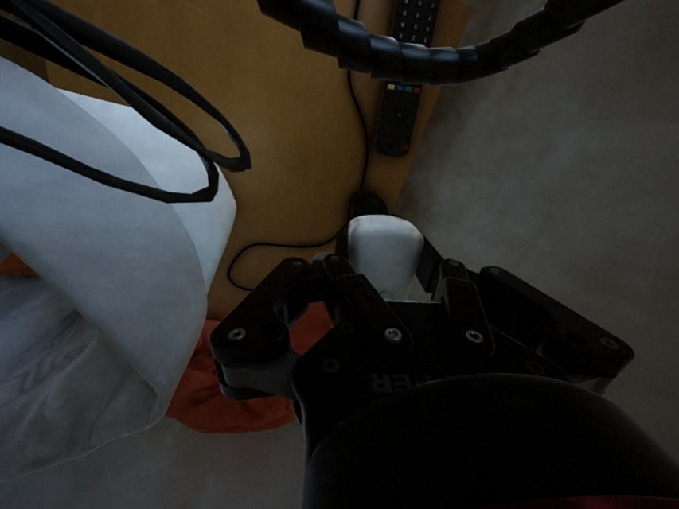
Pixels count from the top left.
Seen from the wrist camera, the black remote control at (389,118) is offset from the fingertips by 0.042 metres right.
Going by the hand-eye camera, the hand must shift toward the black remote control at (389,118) up.
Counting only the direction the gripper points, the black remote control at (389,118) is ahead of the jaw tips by 0.210 metres.
